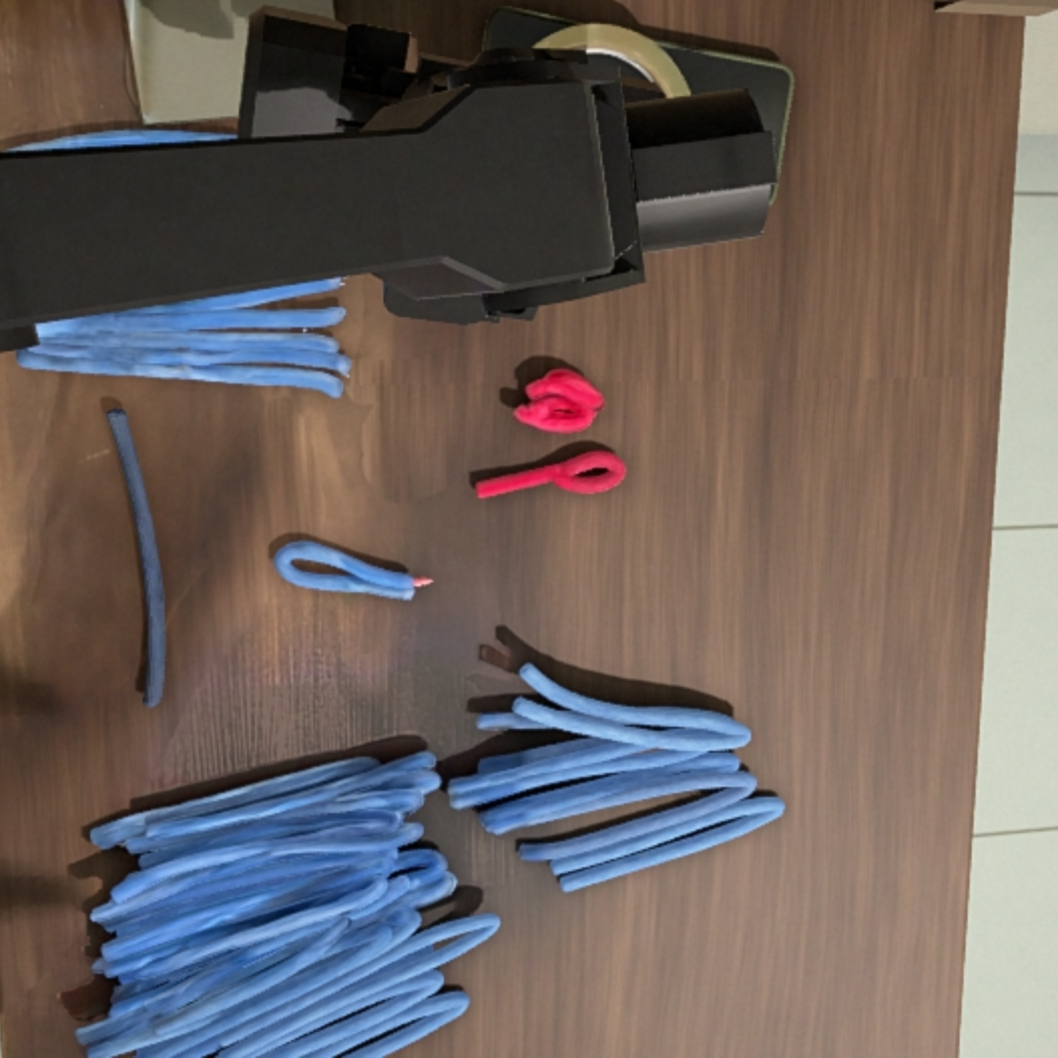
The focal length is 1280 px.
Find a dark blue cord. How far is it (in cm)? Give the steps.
Location: (145, 531)
Edges: (123, 409), (160, 702)
Apparent size = sqrt((160 - 123)**2 + (702 - 409)**2) = 295 px
Real size ~ 15.2 cm
Distance = focal length * real size / apparent size = 1280 * 15.2 / 295 = 66.0 cm
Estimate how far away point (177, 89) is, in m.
0.62
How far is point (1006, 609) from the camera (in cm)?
161.6
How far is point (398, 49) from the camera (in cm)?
55.9
